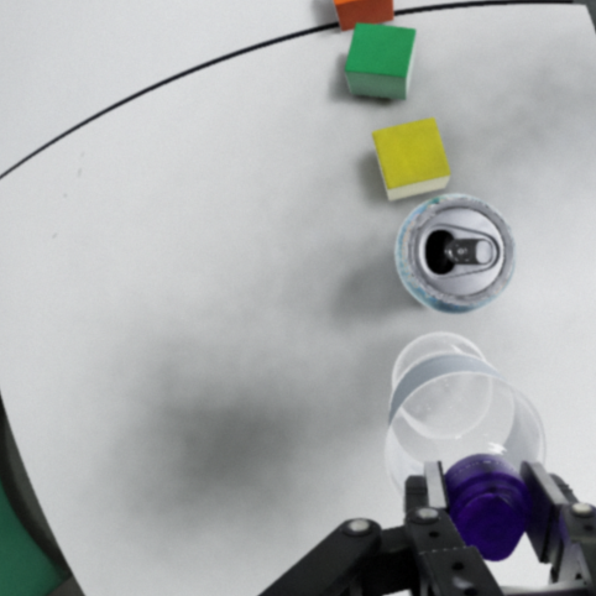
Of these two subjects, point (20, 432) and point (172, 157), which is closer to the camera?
point (172, 157)

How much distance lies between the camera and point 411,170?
1.080 feet

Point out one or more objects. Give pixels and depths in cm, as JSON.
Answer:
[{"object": "green cube", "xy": [385, 55], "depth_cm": 33.2}, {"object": "yellow cube", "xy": [400, 160], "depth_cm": 33.1}, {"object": "blue can", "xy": [476, 259], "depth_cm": 21.1}]

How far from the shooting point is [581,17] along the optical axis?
13.18 inches

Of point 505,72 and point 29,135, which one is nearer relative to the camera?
point 505,72

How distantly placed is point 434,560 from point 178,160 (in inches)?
16.66

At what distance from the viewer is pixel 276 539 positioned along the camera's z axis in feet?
1.369

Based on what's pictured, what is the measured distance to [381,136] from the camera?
33.4cm

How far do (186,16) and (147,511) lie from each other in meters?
0.530

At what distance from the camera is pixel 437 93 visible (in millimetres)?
371

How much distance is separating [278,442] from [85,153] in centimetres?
36.9

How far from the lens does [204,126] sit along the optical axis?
420mm

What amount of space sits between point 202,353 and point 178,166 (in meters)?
0.181

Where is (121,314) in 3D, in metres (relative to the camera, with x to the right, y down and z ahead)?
(-0.181, 0.010, 0.446)

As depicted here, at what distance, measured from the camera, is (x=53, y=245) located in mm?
466

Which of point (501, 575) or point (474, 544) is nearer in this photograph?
point (474, 544)

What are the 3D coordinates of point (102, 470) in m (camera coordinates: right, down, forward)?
(-0.233, 0.179, 0.463)

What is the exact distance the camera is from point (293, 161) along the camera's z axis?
401 millimetres
